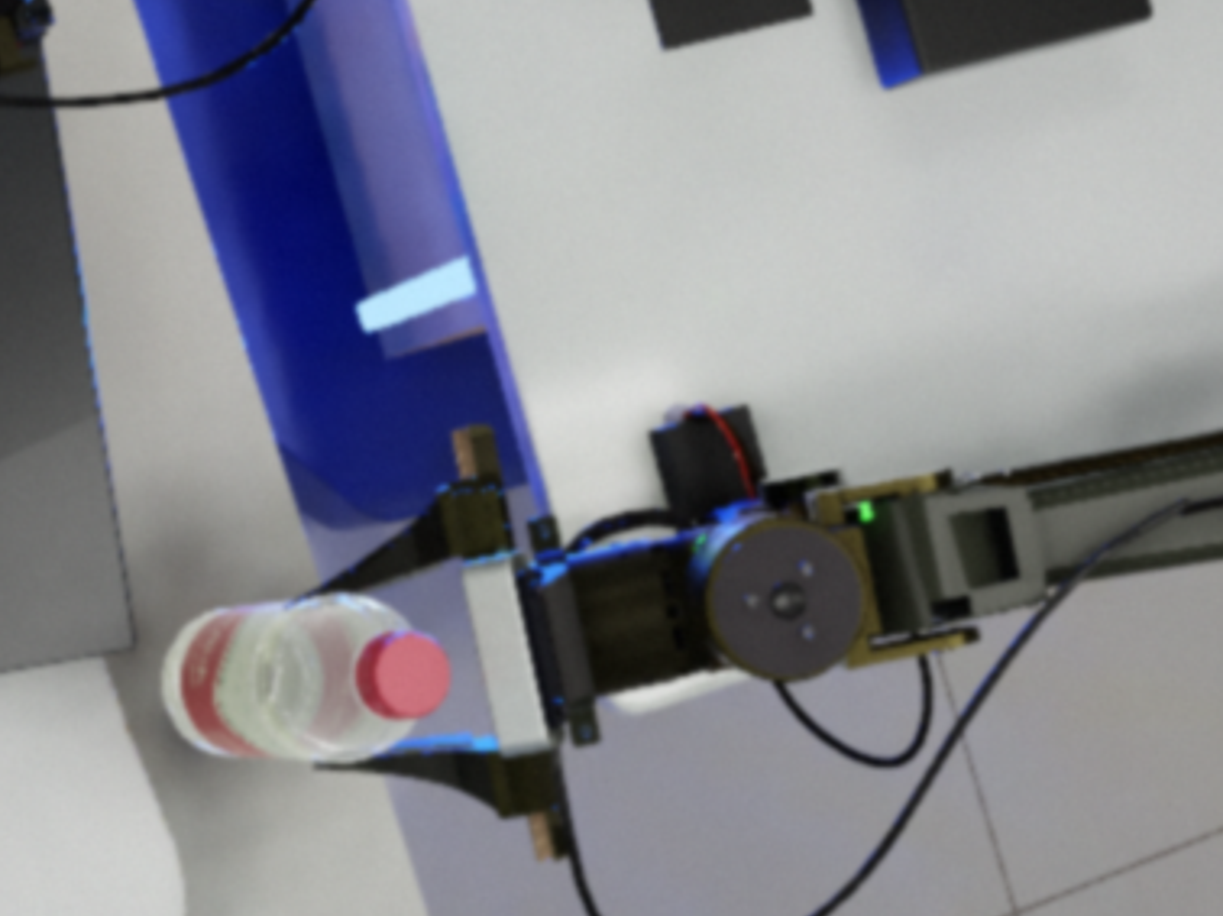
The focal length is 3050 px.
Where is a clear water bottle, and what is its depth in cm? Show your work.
Pixel: (270, 700)
Edge pixels: (285, 602), (291, 756)
Size in pixels = sqrt((291 - 285)^2 + (756 - 602)^2) = 154 px
Actual size: about 6.0 cm
Depth = focal length * actual size / size in pixels = 3050 * 6.0 / 154 = 118.8 cm
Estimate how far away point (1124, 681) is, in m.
2.37
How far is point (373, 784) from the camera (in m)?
1.35
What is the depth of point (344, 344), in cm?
203.0
